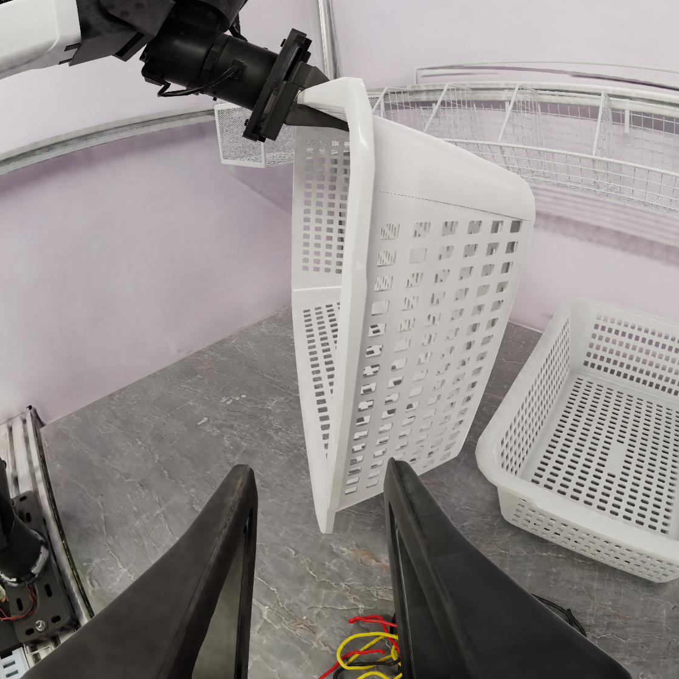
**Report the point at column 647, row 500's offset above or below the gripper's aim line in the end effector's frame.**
22.2 cm down

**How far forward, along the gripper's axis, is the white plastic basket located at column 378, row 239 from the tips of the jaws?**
6.9 cm

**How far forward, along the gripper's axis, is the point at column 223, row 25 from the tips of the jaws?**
30.8 cm

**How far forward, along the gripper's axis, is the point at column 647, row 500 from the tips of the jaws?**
7.4 cm

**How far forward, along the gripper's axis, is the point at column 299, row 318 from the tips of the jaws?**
33.7 cm

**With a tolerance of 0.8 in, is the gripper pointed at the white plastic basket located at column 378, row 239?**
no

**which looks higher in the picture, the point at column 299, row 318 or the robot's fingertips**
the point at column 299, row 318

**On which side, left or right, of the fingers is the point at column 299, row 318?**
left

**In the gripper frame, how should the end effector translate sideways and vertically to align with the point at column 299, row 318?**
2.3 cm left; 14.5 cm down

